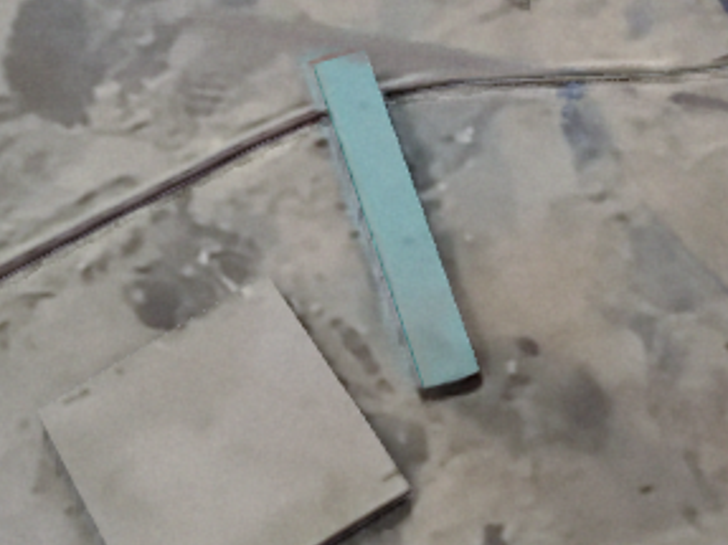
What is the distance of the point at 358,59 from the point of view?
1.084 meters

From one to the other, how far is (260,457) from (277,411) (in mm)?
33

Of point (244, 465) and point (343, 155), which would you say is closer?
point (244, 465)

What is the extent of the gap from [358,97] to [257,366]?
21.3cm

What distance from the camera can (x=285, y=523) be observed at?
96.5 centimetres

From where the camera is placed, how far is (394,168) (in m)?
1.053

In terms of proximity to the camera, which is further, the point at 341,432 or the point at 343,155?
the point at 343,155

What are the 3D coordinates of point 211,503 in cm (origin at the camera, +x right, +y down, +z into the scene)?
(-9.9, 15.0, 97.1)

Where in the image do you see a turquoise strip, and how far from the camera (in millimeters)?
(409, 285), 1023 millimeters

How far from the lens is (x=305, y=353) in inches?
39.57

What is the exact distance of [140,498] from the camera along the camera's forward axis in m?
0.974

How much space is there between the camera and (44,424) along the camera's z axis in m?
0.993

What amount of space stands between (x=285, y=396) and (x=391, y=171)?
18.0cm

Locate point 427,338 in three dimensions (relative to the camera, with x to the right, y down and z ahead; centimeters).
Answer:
(4.3, 4.5, 100.9)

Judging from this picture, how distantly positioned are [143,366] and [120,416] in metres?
0.038

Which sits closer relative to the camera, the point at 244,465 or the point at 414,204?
the point at 244,465

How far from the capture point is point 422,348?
1.006 m

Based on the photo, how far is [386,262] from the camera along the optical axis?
102.9 cm
